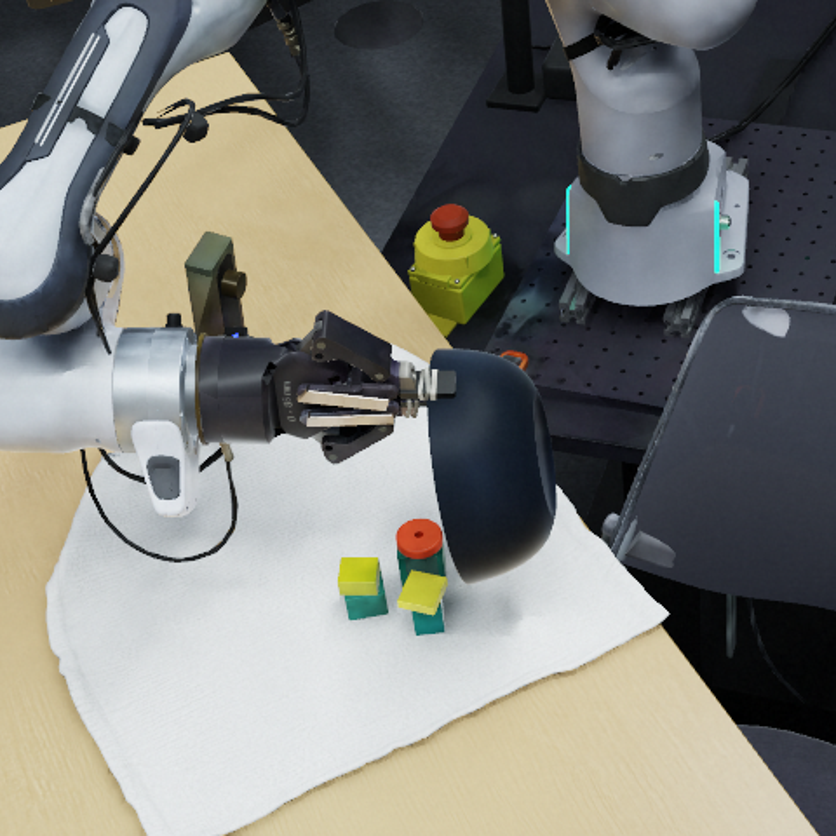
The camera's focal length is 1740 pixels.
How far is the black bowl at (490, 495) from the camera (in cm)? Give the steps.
Real size ~ 15.8 cm
Opposite edges: (478, 350), (506, 572)
Size in the image = sqrt((506 - 478)**2 + (572 - 350)**2) = 224 px
Distance from the camera = focal length * real size / size in the image = 1740 * 15.8 / 224 = 122.7 cm
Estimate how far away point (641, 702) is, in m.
1.262
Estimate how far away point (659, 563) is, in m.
1.404
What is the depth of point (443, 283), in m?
1.733
